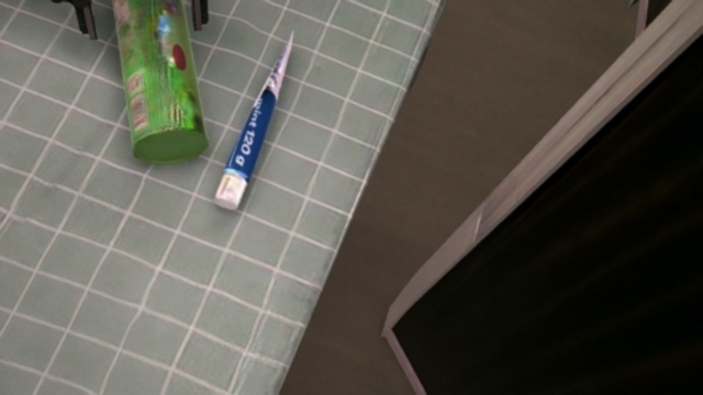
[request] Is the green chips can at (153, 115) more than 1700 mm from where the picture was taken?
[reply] Nope
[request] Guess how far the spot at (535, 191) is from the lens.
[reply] That's 818 mm.
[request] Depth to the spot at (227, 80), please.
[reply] Close to 780 mm.
